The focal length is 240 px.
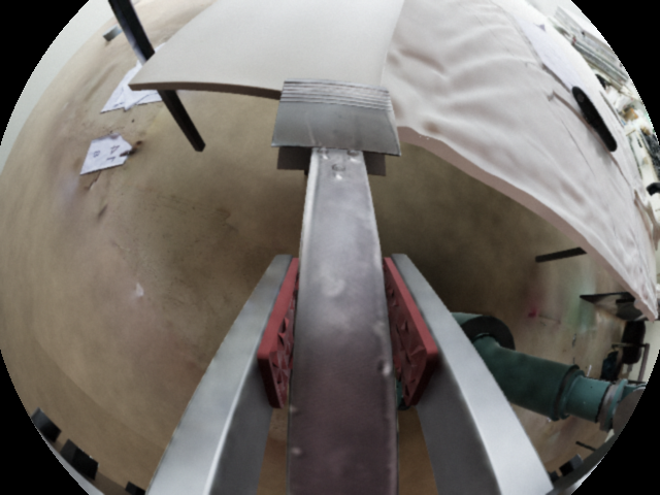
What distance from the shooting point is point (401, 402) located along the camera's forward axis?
76.6cm

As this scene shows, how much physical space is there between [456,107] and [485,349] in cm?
78.8

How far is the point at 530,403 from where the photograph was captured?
14.52 inches

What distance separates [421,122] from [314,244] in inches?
7.62

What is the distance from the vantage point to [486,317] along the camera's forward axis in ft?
2.421

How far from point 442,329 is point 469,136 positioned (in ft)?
0.767

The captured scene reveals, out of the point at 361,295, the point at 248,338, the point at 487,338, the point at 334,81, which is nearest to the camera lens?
the point at 248,338

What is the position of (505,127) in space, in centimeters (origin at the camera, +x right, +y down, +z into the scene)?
(21.5, -14.7, 20.9)

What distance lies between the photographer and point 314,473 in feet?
0.107

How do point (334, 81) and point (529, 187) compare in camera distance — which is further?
point (529, 187)

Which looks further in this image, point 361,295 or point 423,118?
point 423,118

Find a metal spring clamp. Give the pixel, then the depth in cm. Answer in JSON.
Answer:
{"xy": [340, 282], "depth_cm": 6.3}

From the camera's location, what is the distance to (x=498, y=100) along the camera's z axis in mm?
214

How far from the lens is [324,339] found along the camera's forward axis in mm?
52

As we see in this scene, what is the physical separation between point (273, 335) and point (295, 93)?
12.7 centimetres

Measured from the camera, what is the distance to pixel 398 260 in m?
0.065

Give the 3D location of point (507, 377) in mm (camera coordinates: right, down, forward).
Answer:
(516, 378, 480)

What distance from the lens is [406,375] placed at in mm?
41
